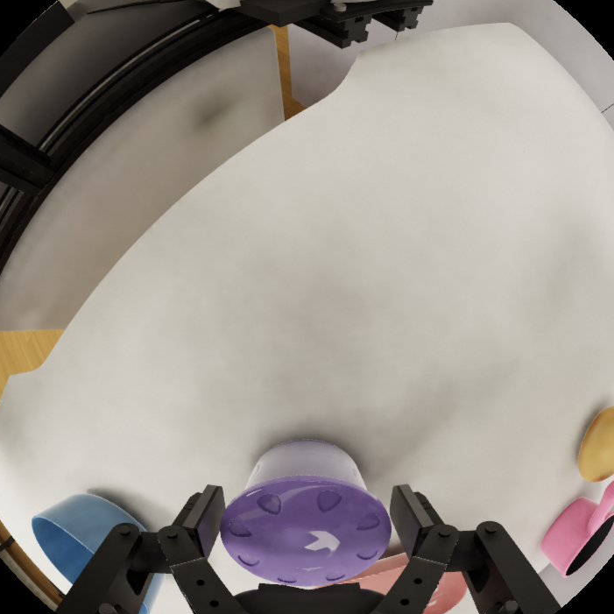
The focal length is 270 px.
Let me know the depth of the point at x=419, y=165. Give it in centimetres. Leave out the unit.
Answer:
14.8
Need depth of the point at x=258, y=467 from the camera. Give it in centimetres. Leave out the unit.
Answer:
12.2
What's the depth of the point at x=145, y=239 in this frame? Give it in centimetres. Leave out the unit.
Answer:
14.5
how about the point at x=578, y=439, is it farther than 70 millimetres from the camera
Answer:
yes
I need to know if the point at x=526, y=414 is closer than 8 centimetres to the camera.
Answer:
no
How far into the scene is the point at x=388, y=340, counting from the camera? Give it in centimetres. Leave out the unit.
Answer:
14.3
